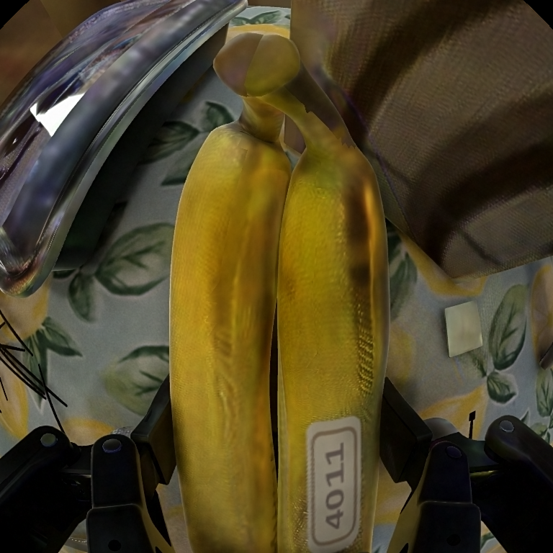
Q1. How much distance separates the camera from the spot at (239, 449)? No need to be exact.
A1. Depth: 0.06 meters.

Q2. How far does the camera sit from the small pale square at (468, 322)? No need to be exact.
A2. The camera is 0.10 meters from the small pale square at (468, 322).

Q3. Measured from the camera, is the spot at (322, 344) farther than the spot at (400, 294)? (Y/N)
A3. N

